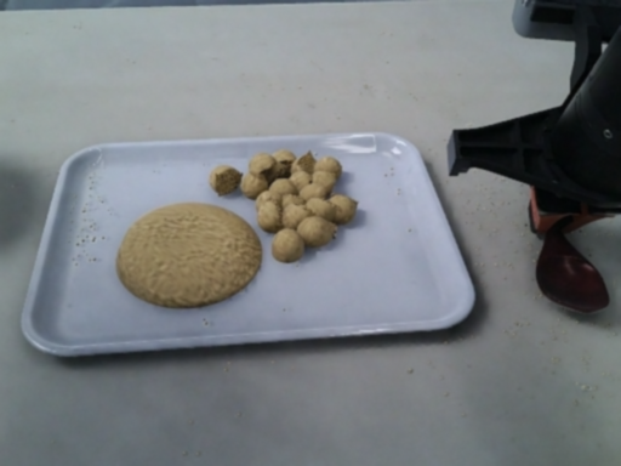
the millet at (x=184, y=270) vs the spot at pixel (x=290, y=77) farther: The spot at pixel (x=290, y=77).
depth reading for the spot at pixel (x=269, y=245): 0.424 m.
range to the spot at pixel (x=181, y=347): 0.351 m.
Euclidean distance the millet at (x=184, y=270) to the spot at pixel (x=497, y=145): 0.191 m.
